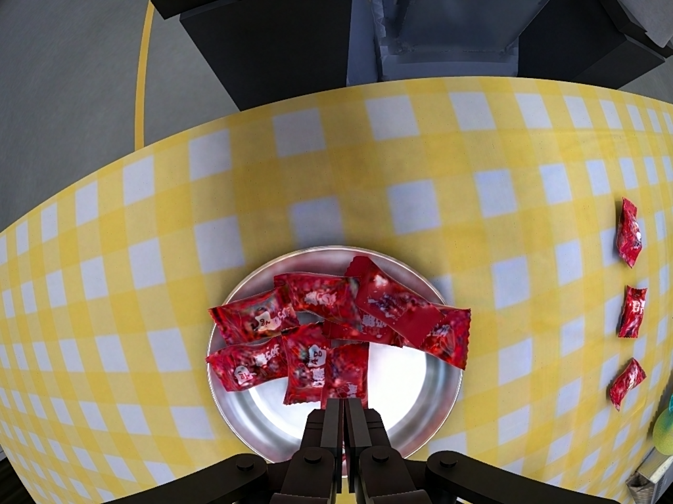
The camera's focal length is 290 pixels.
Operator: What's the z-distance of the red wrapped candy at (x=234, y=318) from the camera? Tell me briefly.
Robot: Depth: 13.2 centimeters.
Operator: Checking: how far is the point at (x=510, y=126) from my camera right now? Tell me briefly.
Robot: Around 15.5 centimeters.
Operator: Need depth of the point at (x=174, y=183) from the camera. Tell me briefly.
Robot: I'd say 15.4 centimeters.
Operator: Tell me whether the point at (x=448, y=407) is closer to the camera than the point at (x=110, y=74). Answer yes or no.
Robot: yes
